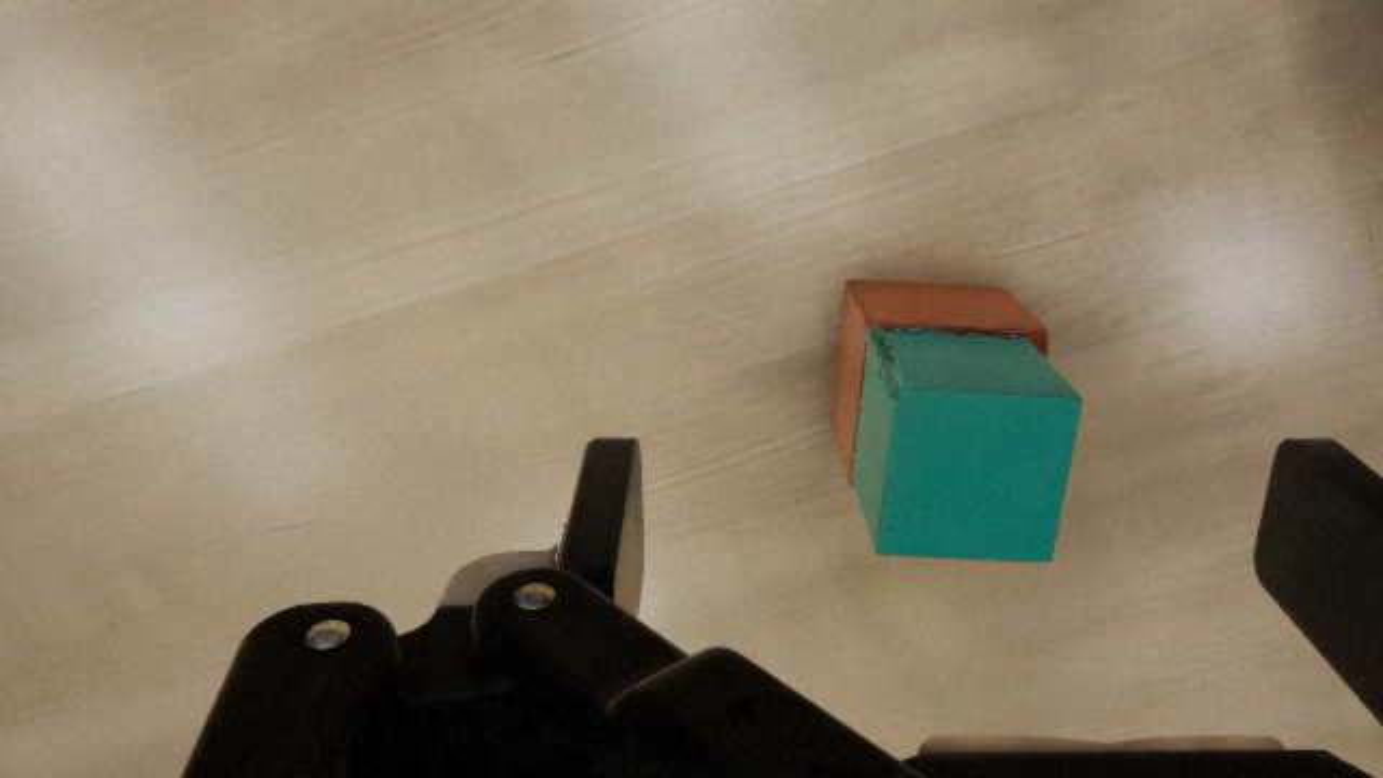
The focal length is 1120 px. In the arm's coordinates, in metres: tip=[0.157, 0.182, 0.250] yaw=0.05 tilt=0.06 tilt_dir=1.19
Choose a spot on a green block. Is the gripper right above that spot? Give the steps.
Green block: at (960, 485)
Going straight down, the gripper lands at: (804, 213)
Offset right in the image: about 0.030 m
Offset up in the image: about -0.048 m
Image right, in the arm's axes = (cos(yaw), sin(yaw)) = (cos(0.05), sin(0.05)) = (0.999, 0.050)
Image up, in the arm's axes = (-sin(yaw), cos(yaw)) = (-0.050, 0.999)
Move = offset right * image right + offset up * image up = 0.030 * (0.999, 0.050) + (-0.048) * (-0.050, 0.999) = (0.032, -0.046) m
Target = tip + move = (0.157, 0.182) + (0.032, -0.046) = (0.189, 0.136) m
Length of the move = sqrt(0.032^2 + (-0.046)^2) = 0.056 m
Lined up (within 0.02 m)? 0.056 >= 0.02, so no
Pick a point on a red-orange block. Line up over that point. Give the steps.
Red-orange block: at (897, 299)
Going straight down, the gripper lands at: (804, 213)
Offset right in the image: about 0.026 m
Offset up in the image: about -0.020 m
Image right, in the arm's axes = (cos(yaw), sin(yaw)) = (cos(0.05), sin(0.05)) = (0.999, 0.050)
Image up, in the arm's axes = (-sin(yaw), cos(yaw)) = (-0.050, 0.999)
Move = offset right * image right + offset up * image up = 0.026 * (0.999, 0.050) + (-0.020) * (-0.050, 0.999) = (0.027, -0.019) m
Target = tip + move = (0.157, 0.182) + (0.027, -0.019) = (0.184, 0.163) m
Length of the move = sqrt(0.027^2 + (-0.019)^2) = 0.033 m
Lined up before moving (within 0.02 m)? 0.033 >= 0.02, so no
